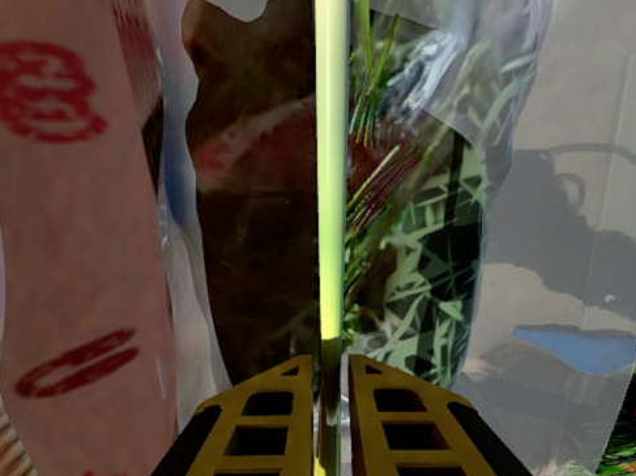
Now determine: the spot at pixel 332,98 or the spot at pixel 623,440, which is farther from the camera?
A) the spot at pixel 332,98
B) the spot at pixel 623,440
B
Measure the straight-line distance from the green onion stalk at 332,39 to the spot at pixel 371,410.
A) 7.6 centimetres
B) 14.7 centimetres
A
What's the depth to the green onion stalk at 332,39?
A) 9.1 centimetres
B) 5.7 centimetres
B
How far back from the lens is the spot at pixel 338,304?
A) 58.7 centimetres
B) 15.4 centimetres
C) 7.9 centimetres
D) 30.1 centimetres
C
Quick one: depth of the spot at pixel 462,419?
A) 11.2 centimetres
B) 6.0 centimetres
B
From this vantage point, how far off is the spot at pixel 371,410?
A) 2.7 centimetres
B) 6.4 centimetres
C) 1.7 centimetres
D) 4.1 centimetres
B
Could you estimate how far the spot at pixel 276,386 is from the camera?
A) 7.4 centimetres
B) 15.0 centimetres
A
